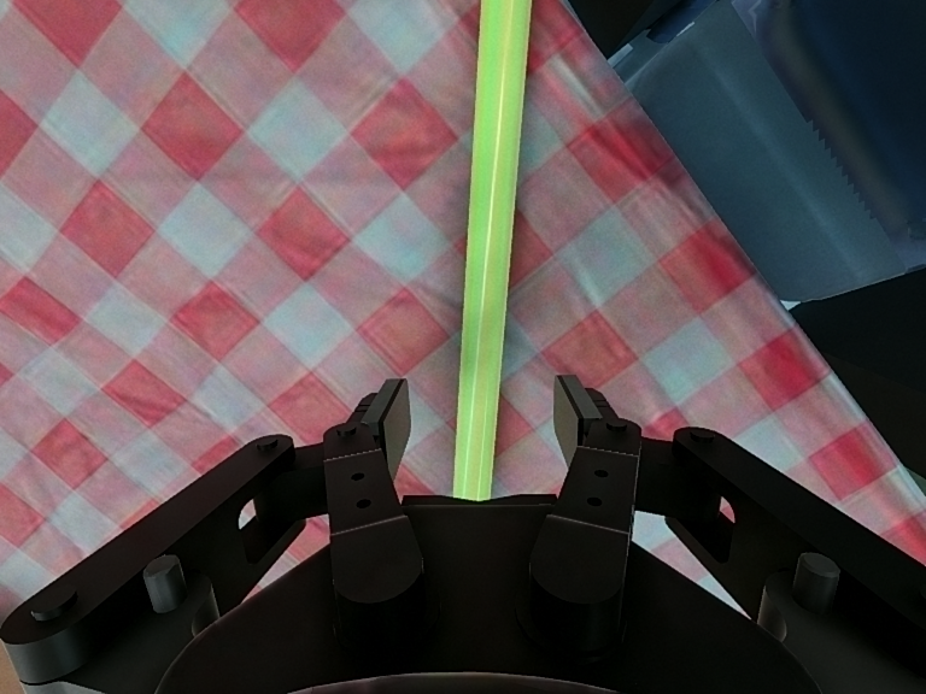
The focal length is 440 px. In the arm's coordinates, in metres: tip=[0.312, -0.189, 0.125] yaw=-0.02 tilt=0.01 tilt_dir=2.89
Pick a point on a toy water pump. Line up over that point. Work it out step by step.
Toy water pump: at (507, 98)
Spot straight below the gripper: (481, 375)
Error right in the image: about 0.012 m
Error up in the image: about 0.103 m
Image right, in the arm's axes = (cos(yaw), sin(yaw)) = (cos(-0.02), sin(-0.02)) = (1.000, -0.020)
Image up, in the arm's axes = (-sin(yaw), cos(yaw)) = (0.020, 1.000)
Move = error right * image right + error up * image up = 0.012 * (1.000, -0.020) + 0.103 * (0.020, 1.000) = (0.014, 0.103) m
Target = tip + move = (0.312, -0.189) + (0.014, 0.103) = (0.326, -0.086) m
Length of the move = sqrt(0.014^2 + 0.103^2) = 0.104 m
Lined up before the move (within 0.02 m)? 0.104 >= 0.02, so no
